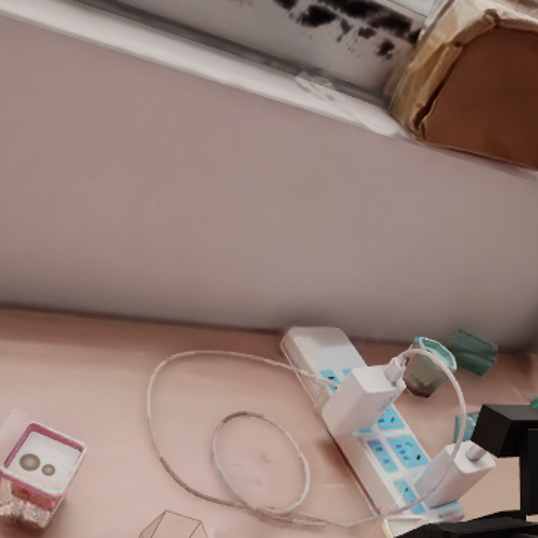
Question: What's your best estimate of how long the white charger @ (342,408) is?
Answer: 8.5 cm

